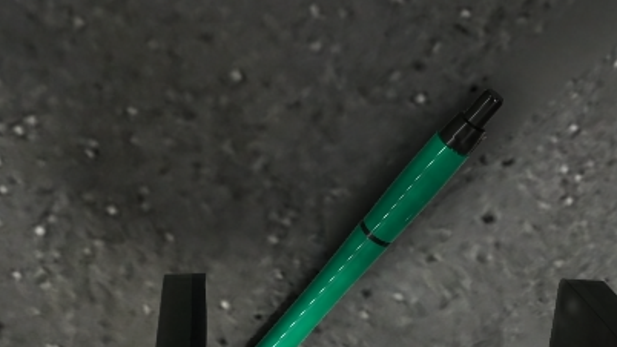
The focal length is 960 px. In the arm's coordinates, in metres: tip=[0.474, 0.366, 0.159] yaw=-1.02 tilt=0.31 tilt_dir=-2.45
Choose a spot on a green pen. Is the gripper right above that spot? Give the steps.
Green pen: at (379, 238)
Going straight down, the gripper lands at: (299, 35)
Offset right in the image ≈ 0.028 m
Offset up in the image ≈ -0.059 m
Image right, in the arm's axes = (cos(yaw), sin(yaw)) = (cos(-1.02), sin(-1.02)) = (0.523, -0.852)
Image up, in the arm's axes = (-sin(yaw), cos(yaw)) = (0.852, 0.523)
Move = offset right * image right + offset up * image up = 0.028 * (0.523, -0.852) + (-0.059) * (0.852, 0.523) = (-0.036, -0.055) m
Target = tip + move = (0.474, 0.366) + (-0.036, -0.055) = (0.438, 0.311) m
Distance to move = sqrt((-0.036)^2 + (-0.055)^2) = 0.066 m
Lined up (within 0.02 m)? 0.066 >= 0.02, so no
